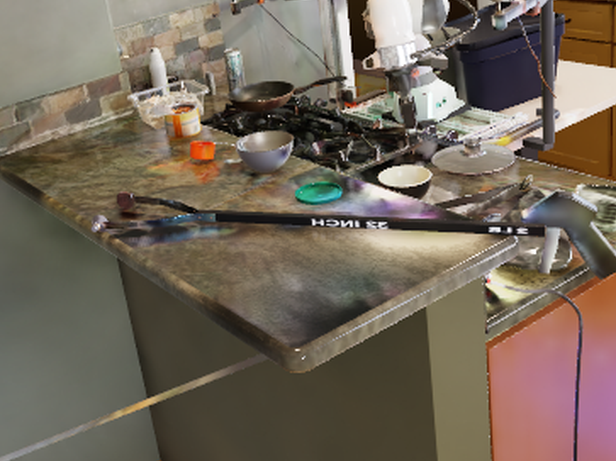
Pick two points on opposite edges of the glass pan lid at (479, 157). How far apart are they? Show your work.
Actual size ≈ 18.8 cm
Edge pixels: (433, 157), (515, 157)
Apparent size = 515 − 433 = 82 px
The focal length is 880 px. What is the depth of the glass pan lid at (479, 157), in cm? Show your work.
Depth = focal length × actual size / apparent size = 880 × 18.8 / 82 = 201.8 cm
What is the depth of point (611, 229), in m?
1.693
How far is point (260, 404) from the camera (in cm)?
196.0
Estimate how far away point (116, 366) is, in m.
2.513
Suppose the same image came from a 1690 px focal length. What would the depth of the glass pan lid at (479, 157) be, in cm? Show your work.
Depth = focal length × actual size / apparent size = 1690 × 18.8 / 82 = 387.5 cm
